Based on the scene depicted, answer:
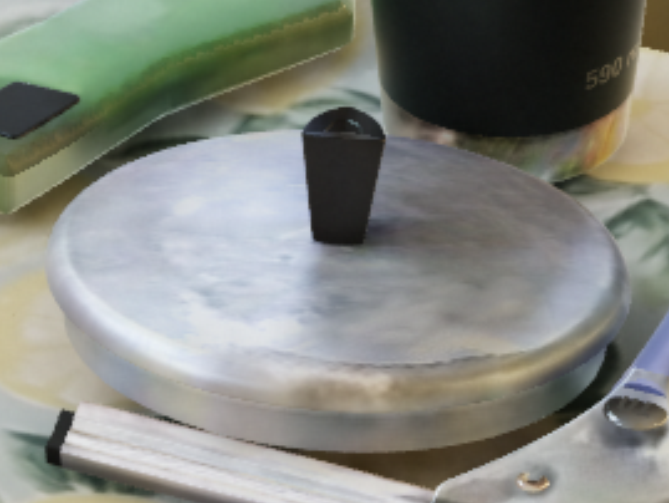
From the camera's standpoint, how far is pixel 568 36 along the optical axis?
1806mm

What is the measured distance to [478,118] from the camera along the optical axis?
5.970 ft

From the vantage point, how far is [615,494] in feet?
5.47

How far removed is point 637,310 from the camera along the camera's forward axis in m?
1.78

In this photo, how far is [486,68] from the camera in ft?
5.94

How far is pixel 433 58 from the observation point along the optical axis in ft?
5.95

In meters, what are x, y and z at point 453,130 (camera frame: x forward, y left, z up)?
(1.825, -0.033, 0.034)

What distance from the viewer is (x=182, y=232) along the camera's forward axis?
1.75 metres

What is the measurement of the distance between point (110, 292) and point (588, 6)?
0.17 m

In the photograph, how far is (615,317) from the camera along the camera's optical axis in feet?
5.67

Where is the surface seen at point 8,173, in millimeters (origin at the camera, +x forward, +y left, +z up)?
(1808, 91, 22)

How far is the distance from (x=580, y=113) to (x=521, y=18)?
4.0 centimetres

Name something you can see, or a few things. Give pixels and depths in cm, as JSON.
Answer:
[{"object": "metal pot lid", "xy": [394, 265], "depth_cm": 173.3}]
